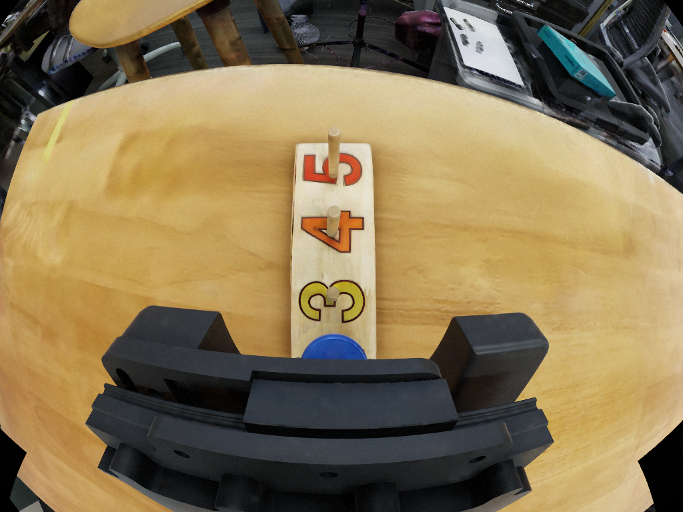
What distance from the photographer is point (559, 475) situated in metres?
0.162

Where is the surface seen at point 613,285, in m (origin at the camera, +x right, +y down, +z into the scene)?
(0.278, 0.030, 0.194)

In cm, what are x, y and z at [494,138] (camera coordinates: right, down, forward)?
(13.7, -10.5, 21.3)

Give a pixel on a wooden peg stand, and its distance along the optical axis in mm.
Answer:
[347,268], 179 mm

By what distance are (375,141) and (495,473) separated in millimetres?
216

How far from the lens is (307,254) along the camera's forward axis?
0.591 feet

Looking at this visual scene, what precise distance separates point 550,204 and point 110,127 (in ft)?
1.457

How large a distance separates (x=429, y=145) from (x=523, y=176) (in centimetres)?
9.2

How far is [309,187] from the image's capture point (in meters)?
0.188

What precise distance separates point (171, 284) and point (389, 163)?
0.620ft

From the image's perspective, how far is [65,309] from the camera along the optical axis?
0.178m

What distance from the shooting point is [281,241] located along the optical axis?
19.3cm

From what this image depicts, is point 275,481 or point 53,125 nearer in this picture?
point 275,481

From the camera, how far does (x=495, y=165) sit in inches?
8.20

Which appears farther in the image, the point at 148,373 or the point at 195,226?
the point at 195,226

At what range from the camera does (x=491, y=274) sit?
193 mm

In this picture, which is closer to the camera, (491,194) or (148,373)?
(148,373)

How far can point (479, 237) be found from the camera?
19.7 centimetres
